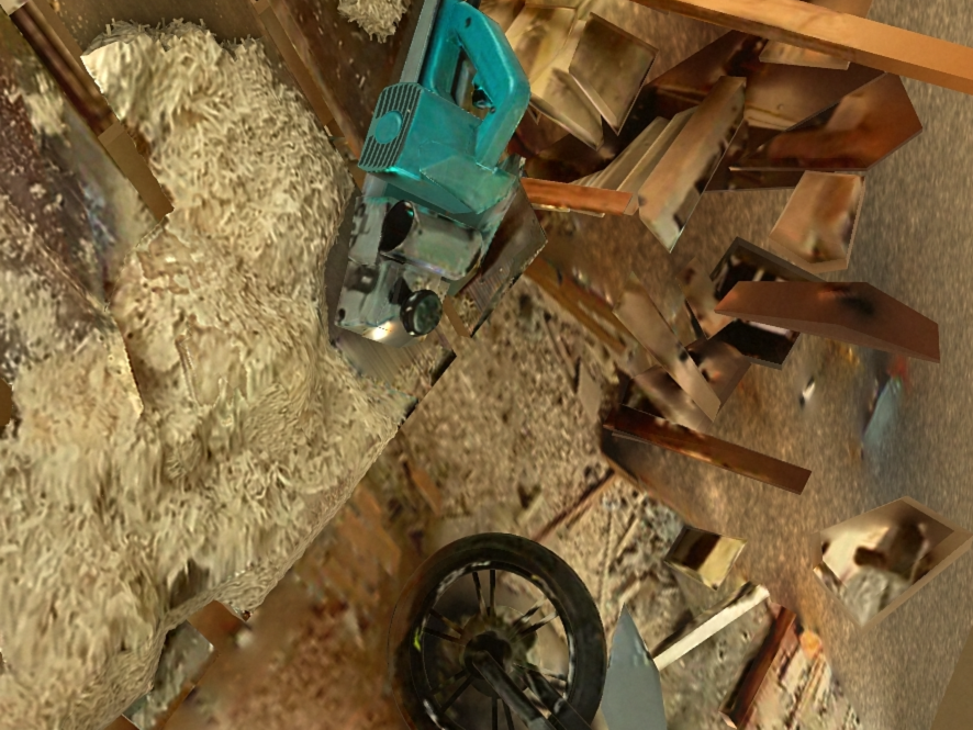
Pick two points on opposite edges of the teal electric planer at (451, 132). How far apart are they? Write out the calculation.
True size ≈ 35.3 cm
Endpoints: (385, 343), (488, 16)
Apparent size = √((488 − 385)² + (343 − 16)²) = 343 px
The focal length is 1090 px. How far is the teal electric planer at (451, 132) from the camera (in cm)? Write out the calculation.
Depth = focal length × true size ÷ apparent size = 1090 × 35.3 ÷ 343 = 112.2 cm
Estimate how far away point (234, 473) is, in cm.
102.7
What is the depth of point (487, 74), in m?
1.099
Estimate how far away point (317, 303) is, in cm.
108.1
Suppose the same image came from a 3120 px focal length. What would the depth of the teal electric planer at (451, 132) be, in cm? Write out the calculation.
Depth = focal length × true size ÷ apparent size = 3120 × 35.3 ÷ 343 = 321.1 cm
